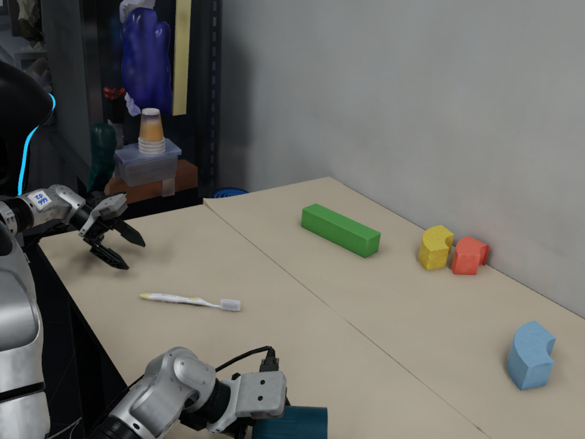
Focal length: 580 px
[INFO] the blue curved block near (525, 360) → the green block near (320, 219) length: 0.56 m
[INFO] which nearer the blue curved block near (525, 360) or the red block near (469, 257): The blue curved block
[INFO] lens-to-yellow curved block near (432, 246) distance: 1.23 m
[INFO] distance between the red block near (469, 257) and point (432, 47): 0.47 m
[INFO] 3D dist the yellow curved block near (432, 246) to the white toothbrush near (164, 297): 0.57 m
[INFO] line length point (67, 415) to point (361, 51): 1.41 m
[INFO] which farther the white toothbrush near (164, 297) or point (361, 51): Point (361, 51)
